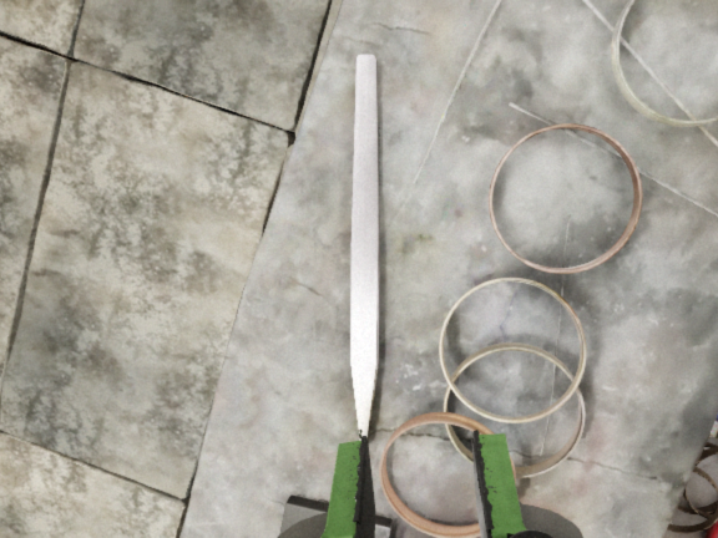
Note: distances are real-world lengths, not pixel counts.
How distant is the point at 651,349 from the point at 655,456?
0.05 metres

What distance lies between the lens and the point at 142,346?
0.957ft

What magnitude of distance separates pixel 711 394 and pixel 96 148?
0.31 metres

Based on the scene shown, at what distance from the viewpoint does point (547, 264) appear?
0.769 ft

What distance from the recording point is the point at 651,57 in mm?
215

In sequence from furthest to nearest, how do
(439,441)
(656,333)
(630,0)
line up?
(439,441), (656,333), (630,0)

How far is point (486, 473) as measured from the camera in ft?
0.43

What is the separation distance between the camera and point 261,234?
27.2 cm

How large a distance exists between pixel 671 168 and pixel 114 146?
0.26 meters

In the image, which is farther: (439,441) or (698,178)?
(439,441)

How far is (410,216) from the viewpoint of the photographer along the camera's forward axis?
0.796ft

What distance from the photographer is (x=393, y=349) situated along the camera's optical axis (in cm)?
25.3

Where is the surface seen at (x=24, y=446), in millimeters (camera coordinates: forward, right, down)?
(314, -180, 96)

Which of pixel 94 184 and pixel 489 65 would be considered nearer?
pixel 489 65

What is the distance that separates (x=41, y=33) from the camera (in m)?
0.28

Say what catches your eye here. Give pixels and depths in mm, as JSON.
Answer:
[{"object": "copper-coloured ring", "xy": [402, 509], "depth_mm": 258}, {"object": "brown ring", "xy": [717, 514], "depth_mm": 413}, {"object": "long pointed strip", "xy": [364, 366], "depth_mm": 247}]

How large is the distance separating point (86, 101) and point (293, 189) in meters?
0.12

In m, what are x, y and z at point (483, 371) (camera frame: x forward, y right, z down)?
(0.247, 0.057, 0.047)
